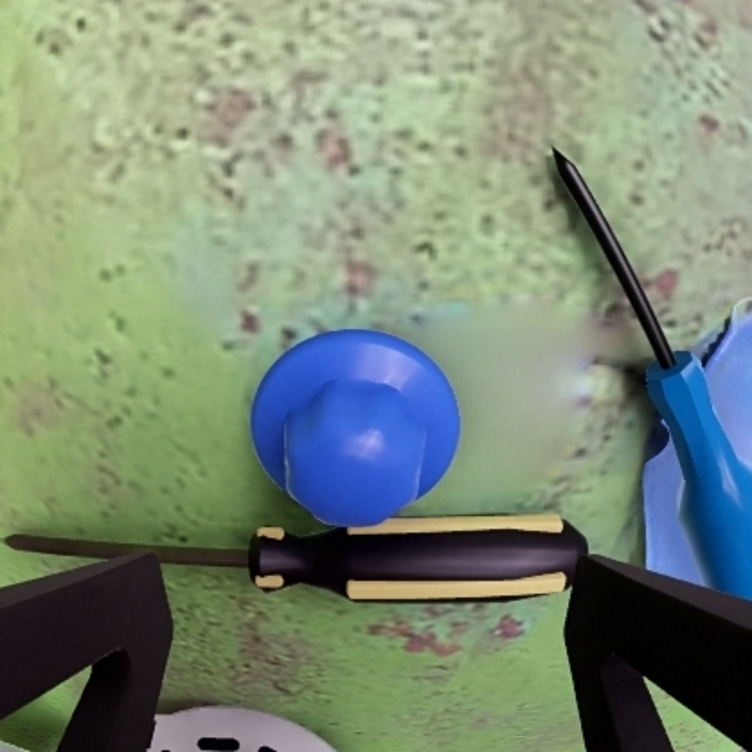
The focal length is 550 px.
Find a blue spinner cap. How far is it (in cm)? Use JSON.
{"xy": [330, 425], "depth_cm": 12.1}
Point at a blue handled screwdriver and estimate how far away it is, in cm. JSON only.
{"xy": [731, 549], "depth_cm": 13.3}
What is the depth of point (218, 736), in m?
0.202
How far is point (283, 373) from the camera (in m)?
0.134
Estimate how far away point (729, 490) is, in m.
0.129
